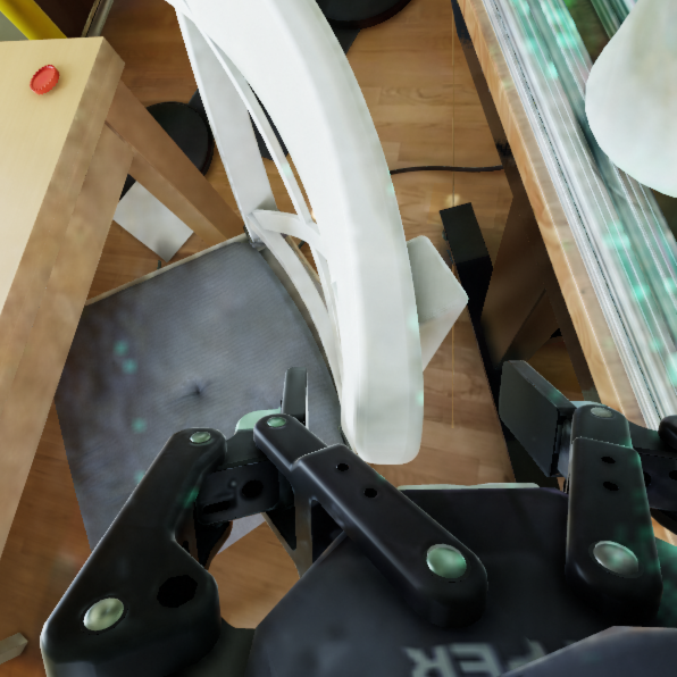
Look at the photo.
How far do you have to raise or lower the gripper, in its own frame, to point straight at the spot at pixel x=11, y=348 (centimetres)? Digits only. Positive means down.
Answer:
7.5
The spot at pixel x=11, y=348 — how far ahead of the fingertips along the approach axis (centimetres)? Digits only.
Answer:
24.1
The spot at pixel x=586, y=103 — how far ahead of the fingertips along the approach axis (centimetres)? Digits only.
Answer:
14.8
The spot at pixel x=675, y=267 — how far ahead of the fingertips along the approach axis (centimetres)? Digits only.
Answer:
10.2
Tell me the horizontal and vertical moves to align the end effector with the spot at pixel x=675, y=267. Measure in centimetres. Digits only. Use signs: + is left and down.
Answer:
[-17.4, -2.4]
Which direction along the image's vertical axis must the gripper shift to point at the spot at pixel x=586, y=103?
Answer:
up
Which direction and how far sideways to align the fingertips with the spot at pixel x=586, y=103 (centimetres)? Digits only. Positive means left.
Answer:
-13.5
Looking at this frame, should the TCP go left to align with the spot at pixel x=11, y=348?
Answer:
Yep.
